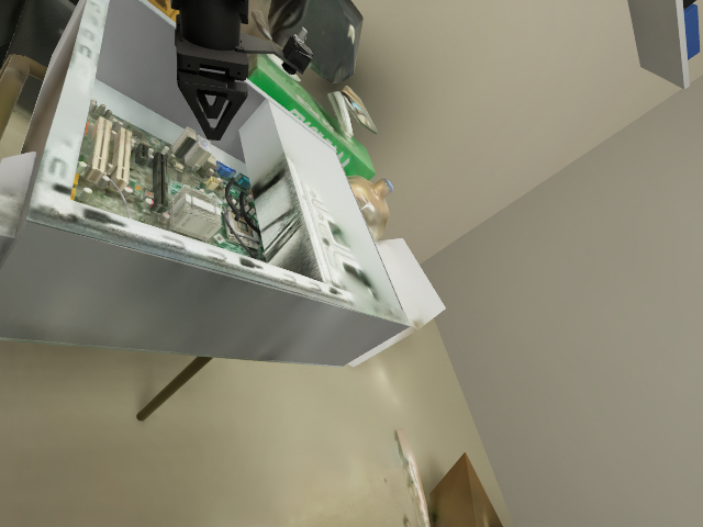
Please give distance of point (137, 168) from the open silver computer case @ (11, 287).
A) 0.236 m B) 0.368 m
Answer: A) 0.236 m
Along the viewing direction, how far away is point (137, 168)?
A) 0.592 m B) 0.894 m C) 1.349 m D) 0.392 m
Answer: D) 0.392 m
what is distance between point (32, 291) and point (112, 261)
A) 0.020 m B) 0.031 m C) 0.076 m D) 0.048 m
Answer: D) 0.048 m
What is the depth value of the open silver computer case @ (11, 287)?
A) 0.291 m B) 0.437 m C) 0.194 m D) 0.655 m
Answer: C) 0.194 m
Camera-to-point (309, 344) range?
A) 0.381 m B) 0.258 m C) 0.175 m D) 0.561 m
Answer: A) 0.381 m
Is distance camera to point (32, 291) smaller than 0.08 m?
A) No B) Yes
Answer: A) No
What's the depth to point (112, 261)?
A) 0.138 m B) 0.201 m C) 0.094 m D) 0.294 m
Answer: B) 0.201 m
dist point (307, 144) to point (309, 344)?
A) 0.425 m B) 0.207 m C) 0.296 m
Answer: C) 0.296 m
